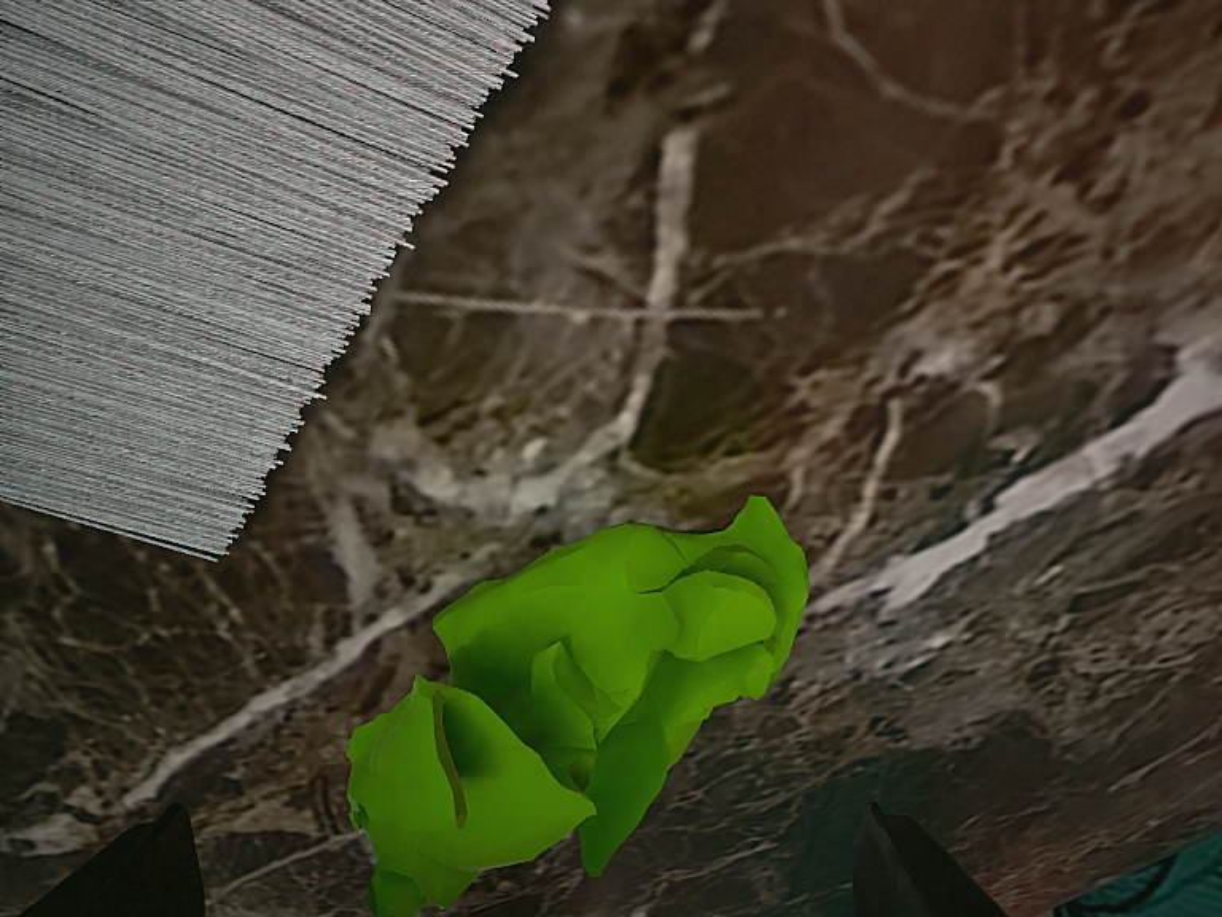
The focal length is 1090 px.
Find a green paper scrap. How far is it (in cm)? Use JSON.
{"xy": [484, 750], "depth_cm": 11.6}
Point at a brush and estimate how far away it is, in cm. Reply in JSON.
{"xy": [112, 274], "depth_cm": 10.0}
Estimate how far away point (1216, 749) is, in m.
0.214
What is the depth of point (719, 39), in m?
0.096
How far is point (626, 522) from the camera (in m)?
0.142
